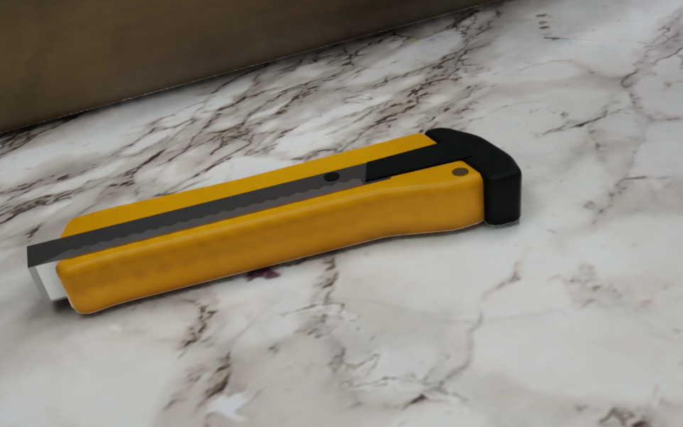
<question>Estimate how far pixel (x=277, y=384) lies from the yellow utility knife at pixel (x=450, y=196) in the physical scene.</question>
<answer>Somewhere around 6.8 cm.</answer>
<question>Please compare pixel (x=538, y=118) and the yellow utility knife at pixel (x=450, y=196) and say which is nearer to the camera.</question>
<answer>Going with the yellow utility knife at pixel (x=450, y=196).</answer>
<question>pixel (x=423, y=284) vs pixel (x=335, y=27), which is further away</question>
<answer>Probably pixel (x=335, y=27).</answer>
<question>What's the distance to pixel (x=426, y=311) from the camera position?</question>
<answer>The depth is 15.9 cm.</answer>
